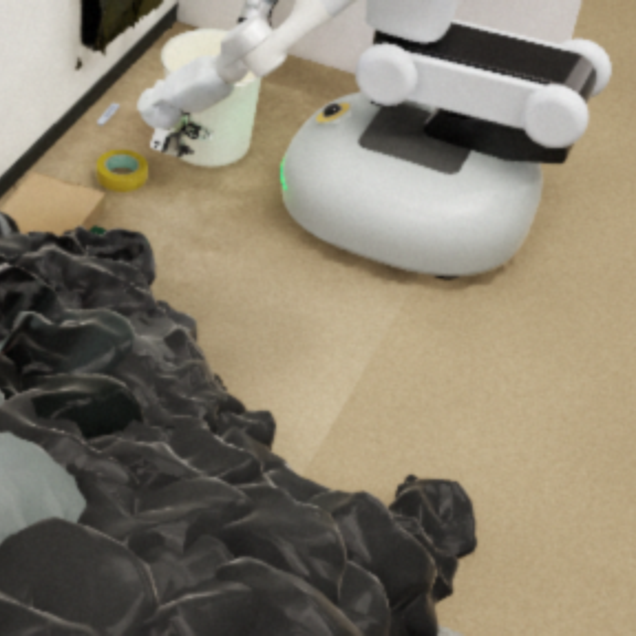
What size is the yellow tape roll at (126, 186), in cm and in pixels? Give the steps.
Actual span ≈ 12.9 cm
Edges: (94, 171), (147, 171)
Span in the image = 147 - 94 = 53 px
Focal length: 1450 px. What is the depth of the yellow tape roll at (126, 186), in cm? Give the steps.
Distance = focal length · actual span / span in the image = 1450 · 12.9 / 53 = 352.9 cm
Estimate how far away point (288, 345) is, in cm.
321.0
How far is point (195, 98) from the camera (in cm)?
319.3
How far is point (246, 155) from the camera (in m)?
3.727
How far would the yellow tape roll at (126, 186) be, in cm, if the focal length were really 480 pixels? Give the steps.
Distance = focal length · actual span / span in the image = 480 · 12.9 / 53 = 116.8 cm
